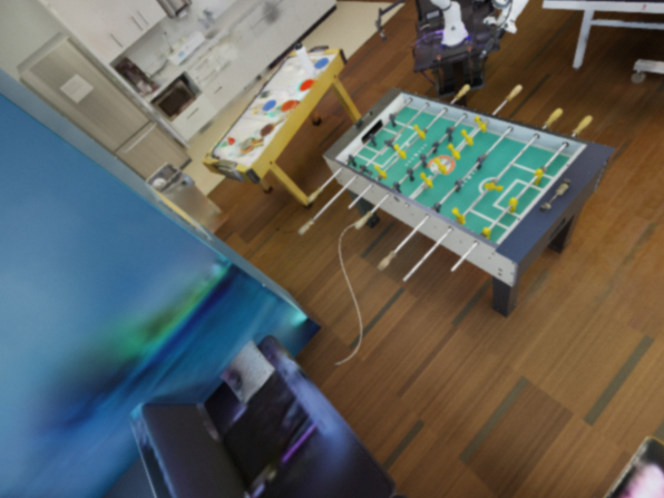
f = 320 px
Relative to the camera, the surface at 653,225 sits at a depth of 200cm.
The distance between the lens and the foosball goalie rod at pixel 485,234 is 154cm.
From the viewpoint of this photo, the surface at 490,289 is 221cm away.
The actual distance between the foosball goalie rod at pixel 485,234 and the surface at 627,330 is close to 112cm.
distance from the surface at 653,225 to the surface at 490,289 is roughly 106cm
The surface at 663,185 sits 209cm from the camera.
From the lens, the surface at 565,110 is about 269cm away.
Along the optical axis, the surface at 439,91 is offset behind the surface at 466,168 by 124cm.
